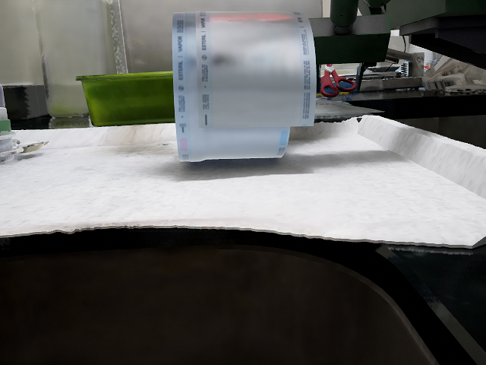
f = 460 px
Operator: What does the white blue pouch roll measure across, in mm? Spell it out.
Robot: one hundred thirteen millimetres
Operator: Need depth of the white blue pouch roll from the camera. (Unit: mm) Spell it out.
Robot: three hundred sixty-nine millimetres
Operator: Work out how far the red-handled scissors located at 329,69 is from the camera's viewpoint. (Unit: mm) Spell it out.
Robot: nine hundred sixty millimetres
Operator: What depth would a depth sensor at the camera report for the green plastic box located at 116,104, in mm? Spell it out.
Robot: six hundred forty-seven millimetres
